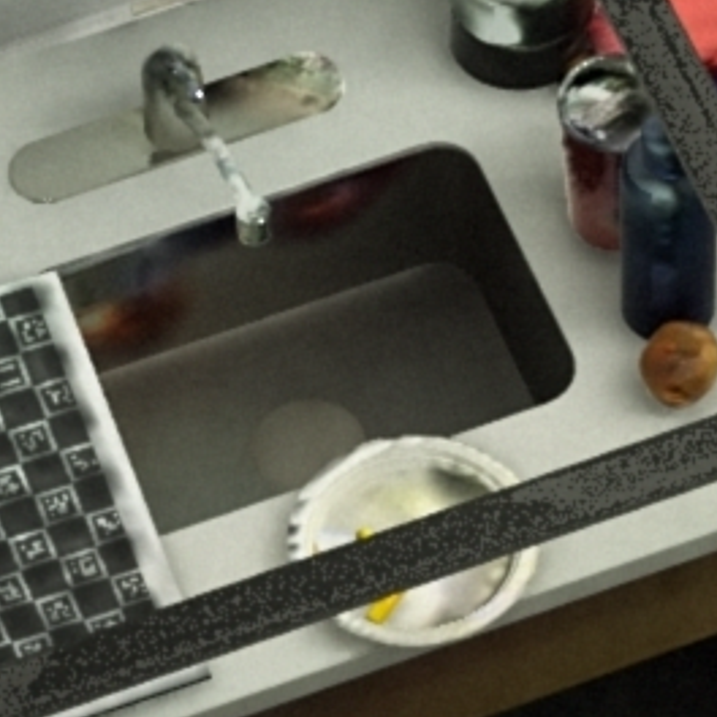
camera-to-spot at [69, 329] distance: 14 ft
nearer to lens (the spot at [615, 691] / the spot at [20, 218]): the spot at [20, 218]
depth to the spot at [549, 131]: 15 ft
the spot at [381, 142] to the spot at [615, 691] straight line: 3 ft
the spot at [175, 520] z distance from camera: 15 ft
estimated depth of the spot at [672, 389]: 14 ft
